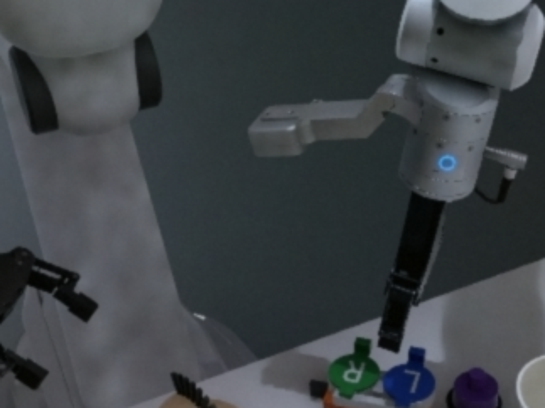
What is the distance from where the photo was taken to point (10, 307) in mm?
757

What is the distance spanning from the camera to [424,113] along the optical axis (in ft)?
2.239

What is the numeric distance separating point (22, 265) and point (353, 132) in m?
0.274

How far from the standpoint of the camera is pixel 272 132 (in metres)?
0.749

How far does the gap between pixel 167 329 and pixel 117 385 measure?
106 mm

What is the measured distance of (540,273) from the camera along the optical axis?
0.999 m

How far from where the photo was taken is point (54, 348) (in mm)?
1644

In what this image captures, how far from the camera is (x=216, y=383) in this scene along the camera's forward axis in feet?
2.970

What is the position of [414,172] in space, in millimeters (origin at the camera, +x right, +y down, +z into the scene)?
(101, -22, 710)

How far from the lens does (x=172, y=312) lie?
150.7cm

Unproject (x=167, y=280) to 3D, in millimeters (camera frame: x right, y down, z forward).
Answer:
(-154, 114, 1512)

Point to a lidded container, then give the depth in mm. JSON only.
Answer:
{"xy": [415, 393], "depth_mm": 824}

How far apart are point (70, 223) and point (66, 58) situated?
38.8cm

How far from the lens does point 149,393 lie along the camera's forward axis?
1473 mm

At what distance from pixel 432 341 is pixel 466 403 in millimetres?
106
